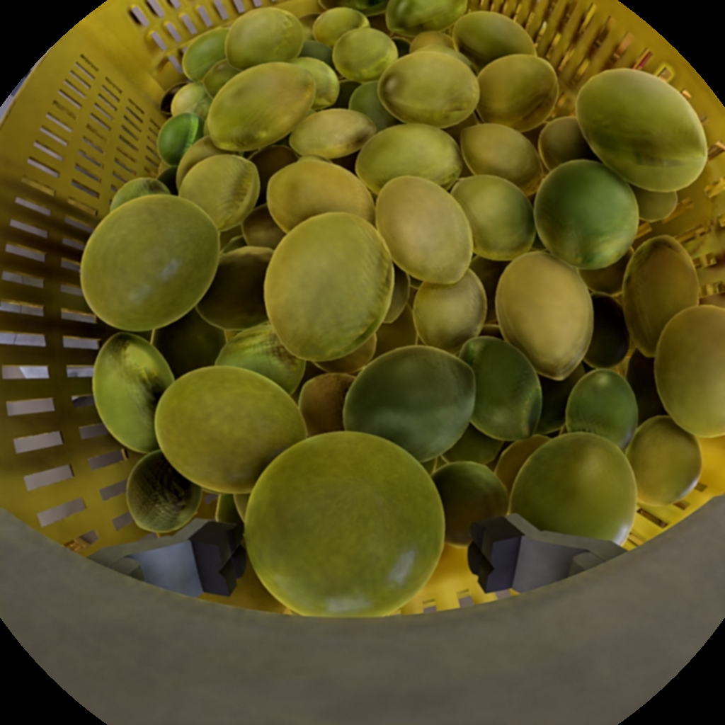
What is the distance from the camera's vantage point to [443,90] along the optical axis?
108 mm

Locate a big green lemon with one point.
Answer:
(625, 151)

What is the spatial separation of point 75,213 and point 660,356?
0.312 metres

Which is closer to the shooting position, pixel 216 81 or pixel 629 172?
pixel 629 172

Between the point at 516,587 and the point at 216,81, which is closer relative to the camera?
the point at 516,587

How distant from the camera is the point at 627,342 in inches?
4.91

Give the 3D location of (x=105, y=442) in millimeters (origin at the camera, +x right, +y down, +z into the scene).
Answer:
(-131, 41, 113)

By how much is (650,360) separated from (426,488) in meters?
0.148

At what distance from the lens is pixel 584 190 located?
0.280 feet

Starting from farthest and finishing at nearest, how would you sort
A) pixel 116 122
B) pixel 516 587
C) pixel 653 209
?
pixel 116 122 → pixel 653 209 → pixel 516 587

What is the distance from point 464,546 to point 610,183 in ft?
0.531

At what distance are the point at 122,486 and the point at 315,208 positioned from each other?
43.3cm

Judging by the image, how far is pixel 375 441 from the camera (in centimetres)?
7.5

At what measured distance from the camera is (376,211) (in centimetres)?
13.2

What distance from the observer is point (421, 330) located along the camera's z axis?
14.9 centimetres

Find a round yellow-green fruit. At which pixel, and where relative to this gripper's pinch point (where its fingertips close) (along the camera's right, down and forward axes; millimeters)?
(355,560), offset (1, -16, -28)

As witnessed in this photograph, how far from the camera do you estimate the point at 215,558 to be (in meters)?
0.061

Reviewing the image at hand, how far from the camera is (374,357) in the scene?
0.591 feet

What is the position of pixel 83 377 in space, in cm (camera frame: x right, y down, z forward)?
(-14.3, 0.8, 11.0)
